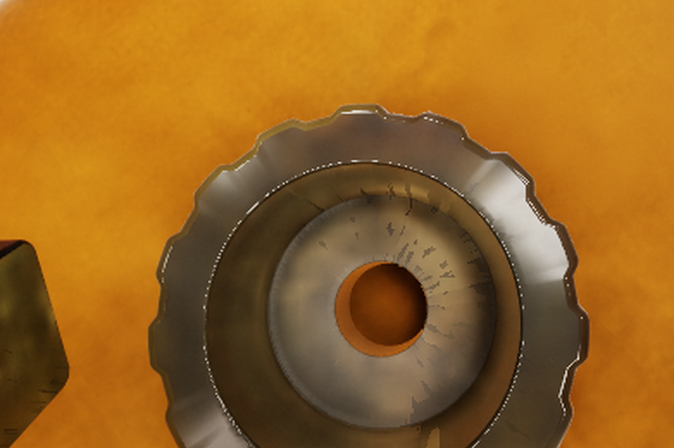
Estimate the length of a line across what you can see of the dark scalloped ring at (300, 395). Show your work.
True size ≈ 5.6 cm
Edges: (149, 324), (589, 324)
Size in pixels = 589 - 149 = 440 px
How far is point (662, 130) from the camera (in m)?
0.10
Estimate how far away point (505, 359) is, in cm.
7.0
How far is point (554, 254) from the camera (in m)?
0.07
